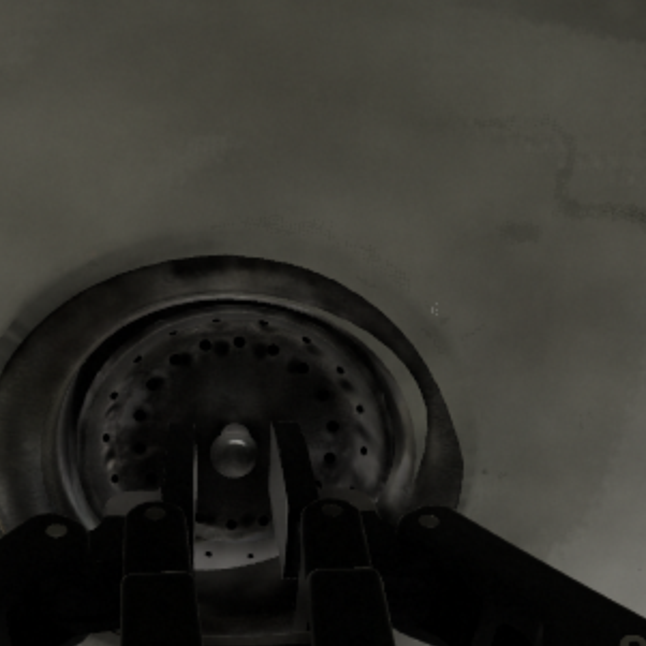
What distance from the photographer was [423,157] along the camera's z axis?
0.13 metres

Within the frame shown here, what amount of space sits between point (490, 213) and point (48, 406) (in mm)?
104

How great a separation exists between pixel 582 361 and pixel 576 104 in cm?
6.0

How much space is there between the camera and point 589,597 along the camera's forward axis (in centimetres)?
10.5

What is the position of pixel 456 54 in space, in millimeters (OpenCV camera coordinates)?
(28, -52, 123)

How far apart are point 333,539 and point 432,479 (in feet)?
0.15

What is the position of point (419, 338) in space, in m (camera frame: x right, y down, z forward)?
(0.021, 0.004, 0.145)

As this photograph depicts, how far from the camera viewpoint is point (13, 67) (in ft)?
0.36

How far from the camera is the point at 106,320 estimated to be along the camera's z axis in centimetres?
13.3

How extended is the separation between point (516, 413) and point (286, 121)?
0.283 feet

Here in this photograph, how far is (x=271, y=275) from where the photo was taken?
135mm

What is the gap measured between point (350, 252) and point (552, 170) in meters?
0.05

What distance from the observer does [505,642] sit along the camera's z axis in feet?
0.38

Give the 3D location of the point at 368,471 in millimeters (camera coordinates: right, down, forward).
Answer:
(13, 40, 178)

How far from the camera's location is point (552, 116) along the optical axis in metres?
0.13

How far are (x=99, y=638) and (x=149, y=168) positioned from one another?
0.12 meters

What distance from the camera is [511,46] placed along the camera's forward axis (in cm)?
12.4

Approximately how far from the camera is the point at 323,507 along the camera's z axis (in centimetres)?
13.0
